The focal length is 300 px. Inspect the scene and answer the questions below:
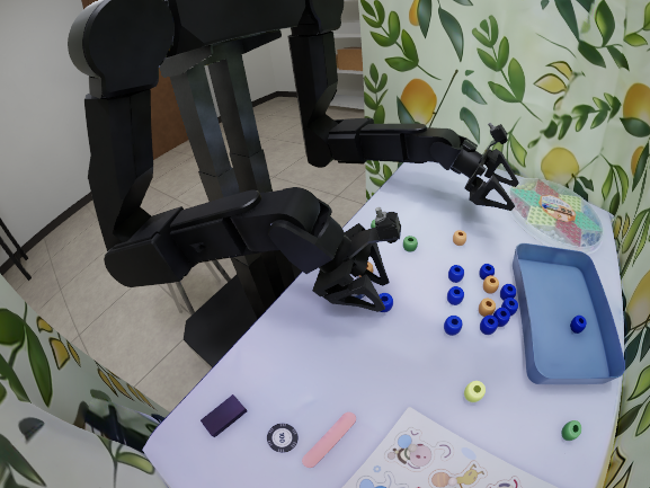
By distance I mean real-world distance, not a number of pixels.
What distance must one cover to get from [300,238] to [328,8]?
0.48 meters

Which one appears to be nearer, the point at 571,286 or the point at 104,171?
the point at 104,171

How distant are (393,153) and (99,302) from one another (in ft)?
6.07

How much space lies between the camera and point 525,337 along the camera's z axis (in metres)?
0.37

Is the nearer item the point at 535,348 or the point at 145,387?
the point at 535,348

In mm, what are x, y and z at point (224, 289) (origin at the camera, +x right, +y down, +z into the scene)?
(-408, 184, 1169)

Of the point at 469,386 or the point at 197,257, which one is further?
the point at 197,257

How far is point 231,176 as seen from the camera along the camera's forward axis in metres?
0.61

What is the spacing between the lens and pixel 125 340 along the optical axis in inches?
50.01

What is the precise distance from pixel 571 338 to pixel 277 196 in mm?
509

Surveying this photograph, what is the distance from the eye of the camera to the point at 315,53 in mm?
535

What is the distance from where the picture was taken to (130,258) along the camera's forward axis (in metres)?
0.40

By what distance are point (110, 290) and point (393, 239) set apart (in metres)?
1.89

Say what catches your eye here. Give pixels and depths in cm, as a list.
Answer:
- blue storage tray (576,284): 42.8 cm
- dark rectangular block (230,409): 34.1 cm
- pink flat stick (332,436): 31.7 cm

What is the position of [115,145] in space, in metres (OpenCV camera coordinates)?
(-0.272, -0.129, 0.311)

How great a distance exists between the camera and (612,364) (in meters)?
0.29

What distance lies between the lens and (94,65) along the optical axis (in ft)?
0.72

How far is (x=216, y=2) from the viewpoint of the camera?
30.3cm
